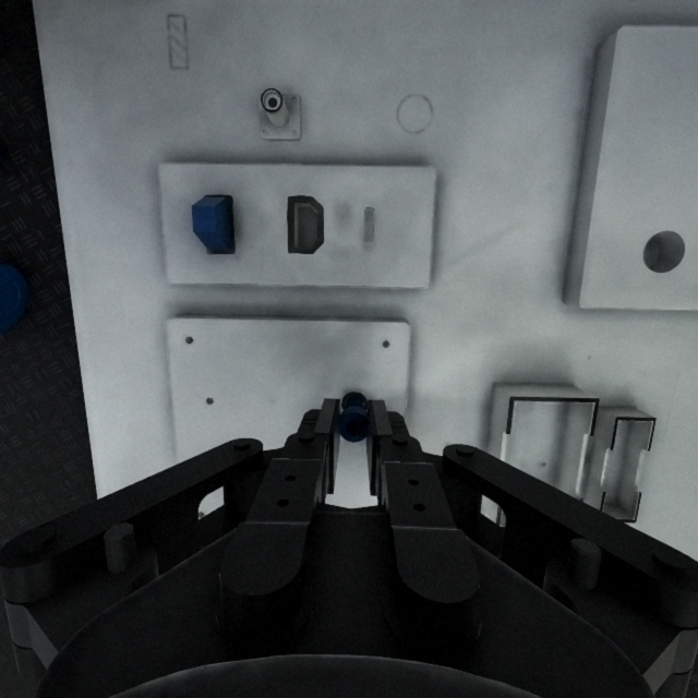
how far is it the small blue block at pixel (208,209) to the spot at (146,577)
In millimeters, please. 122
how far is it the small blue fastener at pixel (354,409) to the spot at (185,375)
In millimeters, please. 83
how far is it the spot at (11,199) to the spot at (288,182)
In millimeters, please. 134
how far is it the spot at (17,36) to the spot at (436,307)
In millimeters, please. 218
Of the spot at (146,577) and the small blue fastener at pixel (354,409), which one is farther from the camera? small blue fastener at pixel (354,409)
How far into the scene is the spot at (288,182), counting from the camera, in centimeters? 15.7
